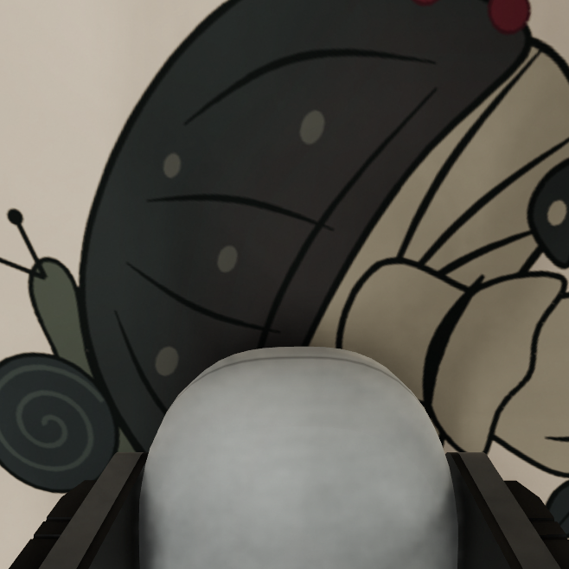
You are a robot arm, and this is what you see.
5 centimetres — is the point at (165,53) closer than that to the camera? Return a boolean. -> False
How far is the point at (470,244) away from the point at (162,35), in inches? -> 3 inches
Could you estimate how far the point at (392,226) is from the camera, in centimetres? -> 12 centimetres
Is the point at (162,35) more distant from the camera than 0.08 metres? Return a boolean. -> True
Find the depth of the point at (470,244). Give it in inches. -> 5 inches
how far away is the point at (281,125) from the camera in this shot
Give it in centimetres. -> 11 centimetres
